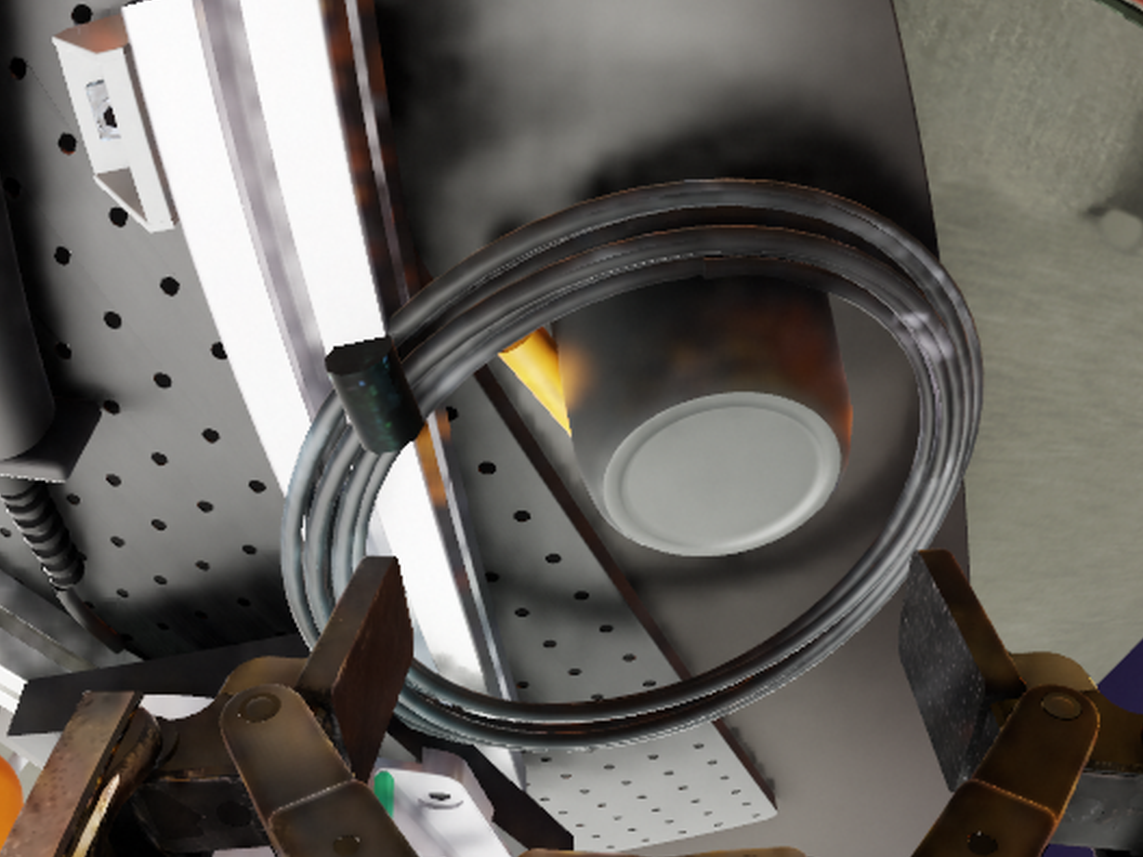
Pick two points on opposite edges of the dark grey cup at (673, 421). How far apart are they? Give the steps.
Actual span: about 6.5 cm
Endpoints: (571, 441), (848, 388)
Span in pixels = sqrt((848 - 571)^2 + (441 - 388)^2) = 282 px
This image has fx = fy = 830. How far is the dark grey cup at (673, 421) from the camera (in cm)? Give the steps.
Depth = focal length * actual span / span in pixels = 830 * 6.5 / 282 = 19.1 cm
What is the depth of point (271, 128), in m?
0.136
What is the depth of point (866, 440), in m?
0.284
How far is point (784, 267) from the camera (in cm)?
19.5
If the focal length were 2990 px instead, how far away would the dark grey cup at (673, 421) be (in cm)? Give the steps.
Depth = focal length * actual span / span in pixels = 2990 * 6.5 / 282 = 68.9 cm
